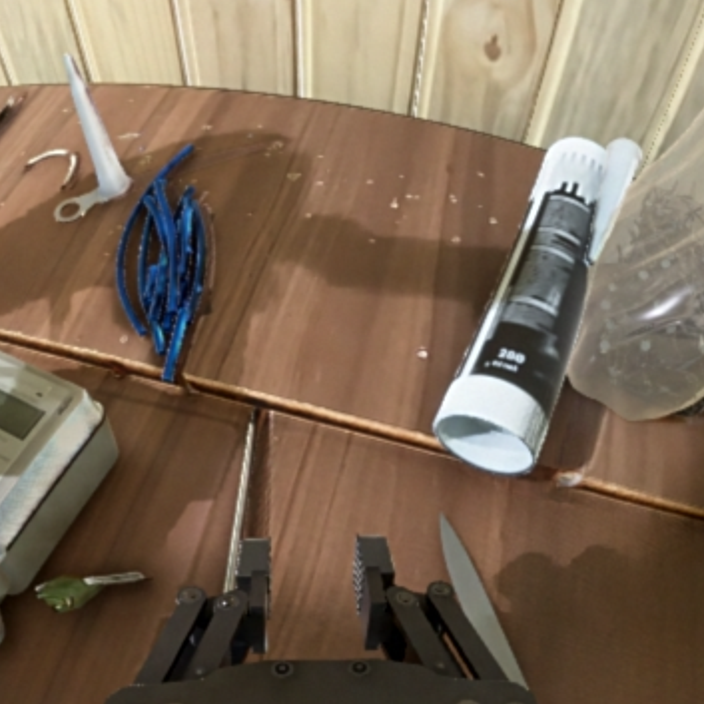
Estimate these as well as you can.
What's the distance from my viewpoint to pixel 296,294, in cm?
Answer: It's about 33.1 centimetres away.
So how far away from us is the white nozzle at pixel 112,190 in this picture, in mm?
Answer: Close to 360 millimetres.
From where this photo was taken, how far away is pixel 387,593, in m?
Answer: Roughly 0.140 metres from the viewpoint.
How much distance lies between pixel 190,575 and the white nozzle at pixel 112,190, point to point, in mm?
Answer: roughly 256 millimetres
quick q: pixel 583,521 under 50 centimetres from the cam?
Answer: yes
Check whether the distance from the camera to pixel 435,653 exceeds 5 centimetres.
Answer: yes
